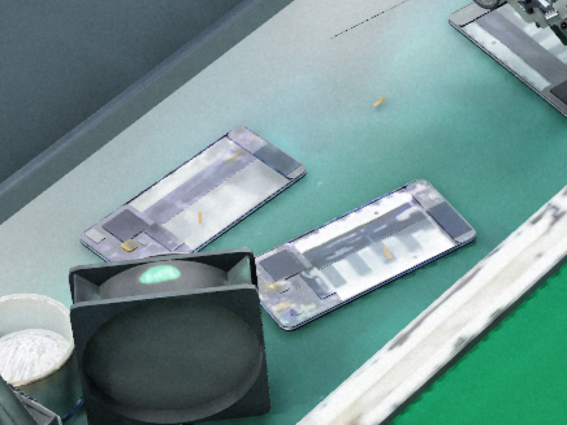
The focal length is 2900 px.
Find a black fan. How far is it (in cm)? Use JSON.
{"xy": [187, 360], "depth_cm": 193.0}
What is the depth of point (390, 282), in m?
2.05
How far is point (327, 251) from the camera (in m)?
2.07
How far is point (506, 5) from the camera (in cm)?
226.9
